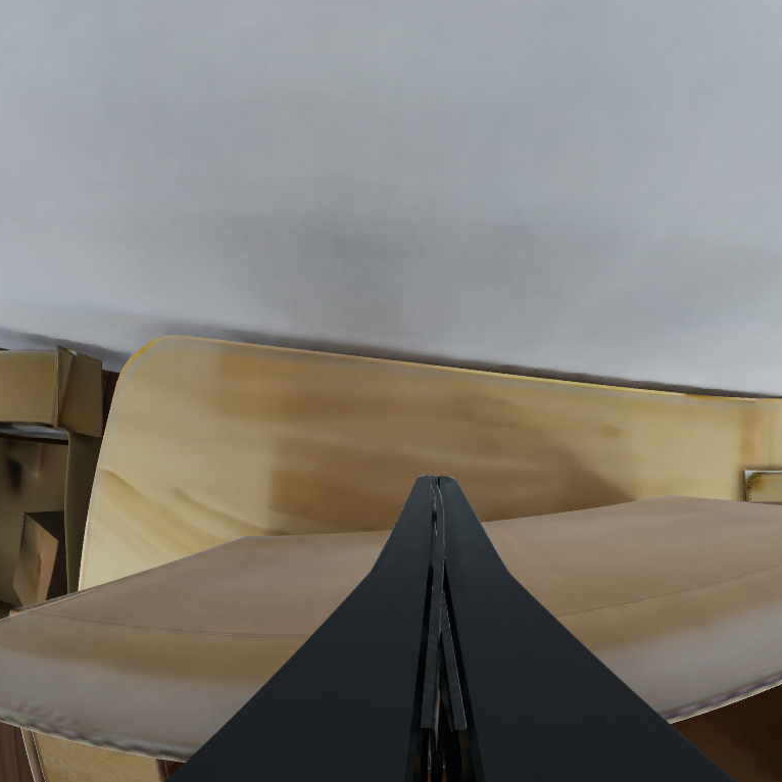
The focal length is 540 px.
axial distance tip to the spot at (670,524) (mm):
117
planar gripper move to the spot at (670,524) (mm; use signs: + is right and down):
(138, 145)
the spot at (589,557) approach-axis distance ahead of gripper (mm):
74
finger-to-spot at (539,391) gap (mm):
410
the spot at (589,557) sideways correction (mm; use signs: + is right):
72
Cam-frame gripper up/down to face the spot at (589,557):
down
